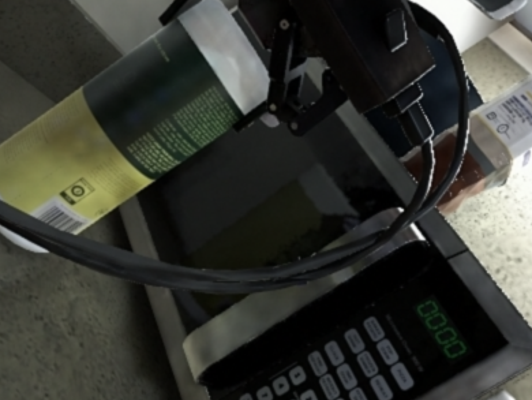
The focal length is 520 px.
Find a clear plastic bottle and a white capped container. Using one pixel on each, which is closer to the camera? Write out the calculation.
Clear plastic bottle: at (520, 130), depth ≈ 44.0 cm
White capped container: at (32, 174), depth ≈ 34.7 cm
Compare the depths: 34.7 < 44.0
Closer to the camera: white capped container
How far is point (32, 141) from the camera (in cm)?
35.1
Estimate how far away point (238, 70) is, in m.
0.342
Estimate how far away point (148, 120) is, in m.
0.343
